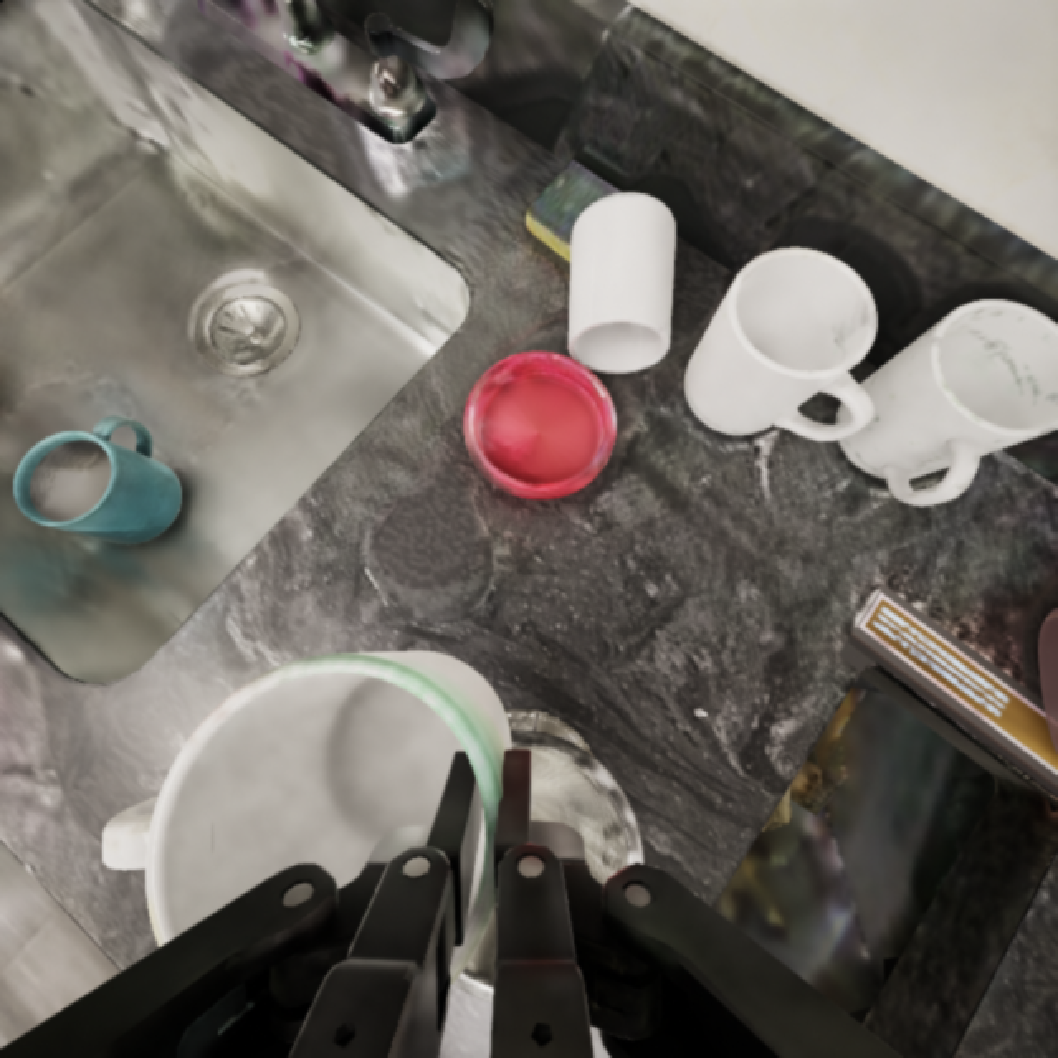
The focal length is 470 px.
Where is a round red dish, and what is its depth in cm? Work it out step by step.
Pixel: (521, 404)
Endpoints: (462, 425), (616, 425)
Span in the image = 616 − 462 = 154 px
Actual span ≈ 10.1 cm
Depth = focal length × actual span / span in the image = 470 × 10.1 / 154 = 30.8 cm
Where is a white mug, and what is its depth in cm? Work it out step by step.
Pixel: (743, 372)
Endpoints: (778, 426), (785, 248)
Span in the image = √((785 − 778)² + (426 − 248)²) = 178 px
Actual span ≈ 10.3 cm
Depth = focal length × actual span / span in the image = 470 × 10.3 / 178 = 27.2 cm
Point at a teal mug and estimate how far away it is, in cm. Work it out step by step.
Pixel: (53, 478)
Endpoints: (77, 431), (114, 542)
Span in the image = √((114 − 77)² + (542 − 431)²) = 117 px
Actual span ≈ 9.8 cm
Depth = focal length × actual span / span in the image = 470 × 9.8 / 117 = 39.4 cm
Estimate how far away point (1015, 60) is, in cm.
21.2
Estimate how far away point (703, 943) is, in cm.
7.1
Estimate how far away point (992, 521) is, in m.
0.33
